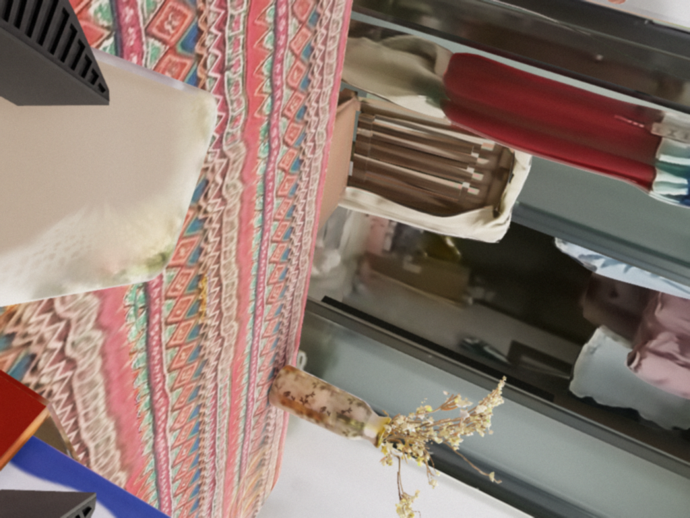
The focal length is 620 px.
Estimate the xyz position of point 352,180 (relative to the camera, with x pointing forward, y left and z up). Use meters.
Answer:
(1.933, -0.022, 0.244)

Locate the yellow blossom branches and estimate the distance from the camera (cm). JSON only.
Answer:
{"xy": [416, 440], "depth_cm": 96.4}

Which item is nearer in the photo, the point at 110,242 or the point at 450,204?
the point at 110,242

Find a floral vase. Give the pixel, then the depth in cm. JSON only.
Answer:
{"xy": [291, 388], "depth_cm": 97.4}

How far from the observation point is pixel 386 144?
5.936ft

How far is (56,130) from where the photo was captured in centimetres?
22.6

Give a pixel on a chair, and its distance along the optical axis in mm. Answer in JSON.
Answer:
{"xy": [492, 158], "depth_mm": 1718}

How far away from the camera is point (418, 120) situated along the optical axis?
1.701 m

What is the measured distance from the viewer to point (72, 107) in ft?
0.751

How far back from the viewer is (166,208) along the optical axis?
31.3 cm

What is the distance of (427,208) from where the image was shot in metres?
1.907

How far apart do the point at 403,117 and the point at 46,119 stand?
1550mm

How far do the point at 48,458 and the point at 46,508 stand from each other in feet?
0.679

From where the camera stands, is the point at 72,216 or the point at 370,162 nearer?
the point at 72,216

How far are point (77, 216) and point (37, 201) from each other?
0.079ft

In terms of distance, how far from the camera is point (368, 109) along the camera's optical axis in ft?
5.674

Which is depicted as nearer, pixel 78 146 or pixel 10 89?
pixel 10 89

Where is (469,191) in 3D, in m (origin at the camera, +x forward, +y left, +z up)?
(1.818, -0.365, 0.196)

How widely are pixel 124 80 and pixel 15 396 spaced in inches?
7.73

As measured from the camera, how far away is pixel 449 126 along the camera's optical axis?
1682 mm
